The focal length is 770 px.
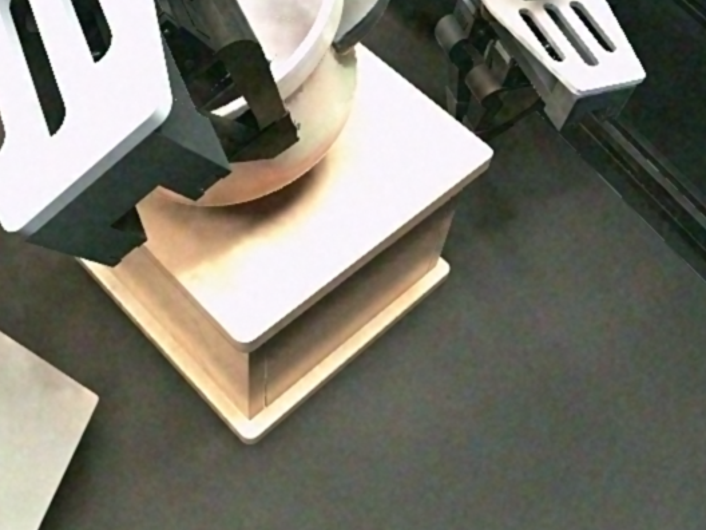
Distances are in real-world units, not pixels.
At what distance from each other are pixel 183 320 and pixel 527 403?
18.3cm

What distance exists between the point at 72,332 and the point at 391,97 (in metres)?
0.202

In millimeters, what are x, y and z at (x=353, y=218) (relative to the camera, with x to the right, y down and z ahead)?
(0, -19, 325)

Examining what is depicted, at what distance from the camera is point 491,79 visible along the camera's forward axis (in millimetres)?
398

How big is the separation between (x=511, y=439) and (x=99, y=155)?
306 mm

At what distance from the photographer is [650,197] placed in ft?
1.597

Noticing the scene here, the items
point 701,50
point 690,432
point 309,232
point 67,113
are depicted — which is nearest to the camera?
point 67,113

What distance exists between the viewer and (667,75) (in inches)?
21.98

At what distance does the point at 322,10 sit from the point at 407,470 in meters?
0.227

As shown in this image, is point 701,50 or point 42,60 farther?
point 701,50

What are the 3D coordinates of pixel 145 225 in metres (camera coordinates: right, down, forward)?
(-0.083, -0.016, 0.314)

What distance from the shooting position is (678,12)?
59.9 centimetres

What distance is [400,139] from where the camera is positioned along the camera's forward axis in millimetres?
351

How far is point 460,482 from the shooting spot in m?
0.382

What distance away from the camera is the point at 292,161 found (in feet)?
0.945

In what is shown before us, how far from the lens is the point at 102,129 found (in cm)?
14.1

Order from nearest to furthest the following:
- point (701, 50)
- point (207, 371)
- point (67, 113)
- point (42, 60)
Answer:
point (67, 113), point (42, 60), point (207, 371), point (701, 50)

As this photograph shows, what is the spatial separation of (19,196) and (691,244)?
0.425 meters

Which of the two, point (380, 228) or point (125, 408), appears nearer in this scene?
point (380, 228)

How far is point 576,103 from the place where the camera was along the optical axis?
13.68 inches

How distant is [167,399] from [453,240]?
0.186 metres

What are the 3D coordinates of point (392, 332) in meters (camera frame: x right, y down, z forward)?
(0.022, 0.037, 0.423)

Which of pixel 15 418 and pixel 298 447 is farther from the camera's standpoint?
pixel 298 447
